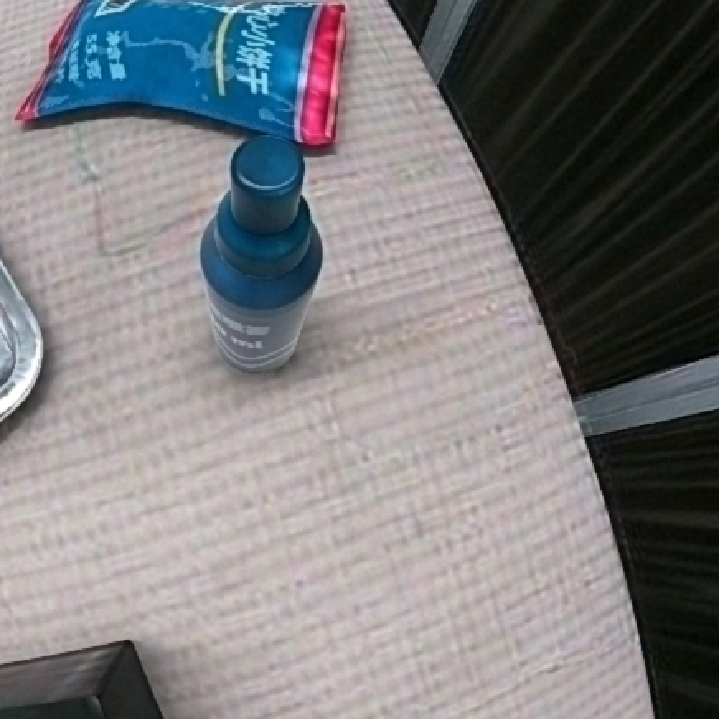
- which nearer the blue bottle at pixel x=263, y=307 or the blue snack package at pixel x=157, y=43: the blue bottle
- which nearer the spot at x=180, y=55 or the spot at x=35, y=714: the spot at x=35, y=714
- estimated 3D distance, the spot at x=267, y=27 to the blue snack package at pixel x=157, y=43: 6.6cm
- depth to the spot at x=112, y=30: 25.1cm
